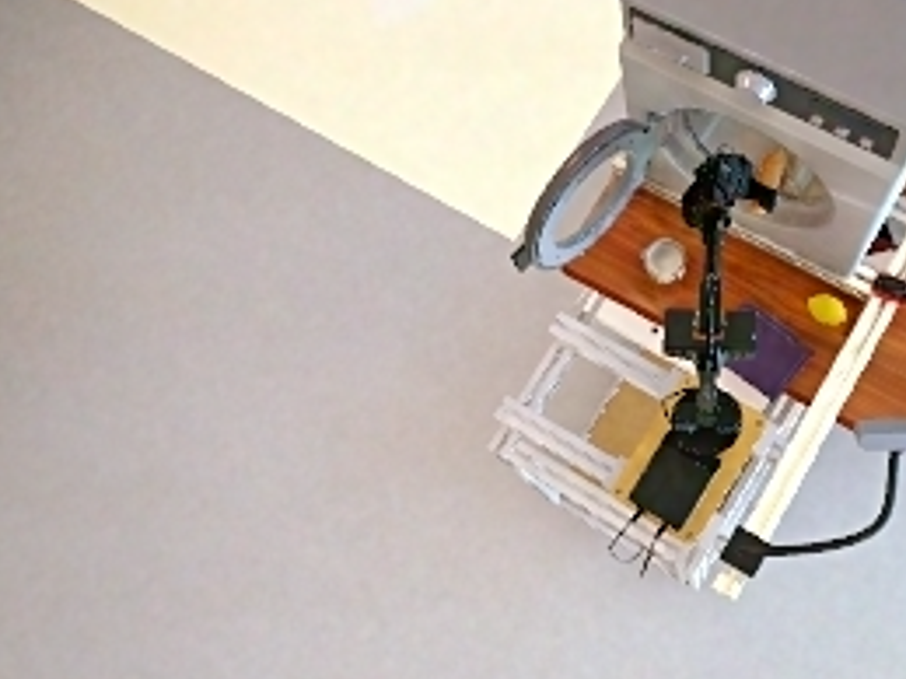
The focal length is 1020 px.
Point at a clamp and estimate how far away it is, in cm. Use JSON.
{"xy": [904, 299], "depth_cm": 149.7}
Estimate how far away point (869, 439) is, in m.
1.104
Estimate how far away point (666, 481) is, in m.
1.437
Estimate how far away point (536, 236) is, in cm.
135.5
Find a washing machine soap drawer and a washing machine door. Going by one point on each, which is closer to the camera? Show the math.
Washing machine soap drawer: pixel (641, 33), depth: about 123.3 cm
Washing machine door: pixel (554, 222), depth: about 135.9 cm
Comparison: 123.3 < 135.9
Answer: washing machine soap drawer
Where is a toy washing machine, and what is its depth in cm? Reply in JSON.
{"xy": [827, 61], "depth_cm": 113.3}
